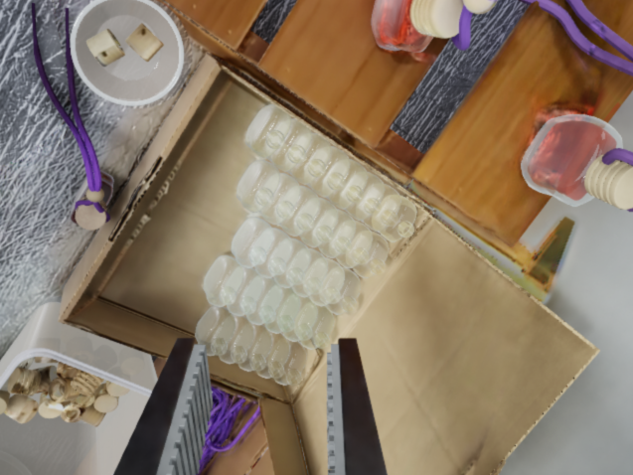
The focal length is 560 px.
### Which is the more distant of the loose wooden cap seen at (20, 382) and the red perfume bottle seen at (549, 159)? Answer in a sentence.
The loose wooden cap is more distant.

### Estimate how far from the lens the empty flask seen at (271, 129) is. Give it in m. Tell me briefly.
0.391m.

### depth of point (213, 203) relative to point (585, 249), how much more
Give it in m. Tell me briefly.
Close to 0.107m.

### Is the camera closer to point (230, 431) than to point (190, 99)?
no

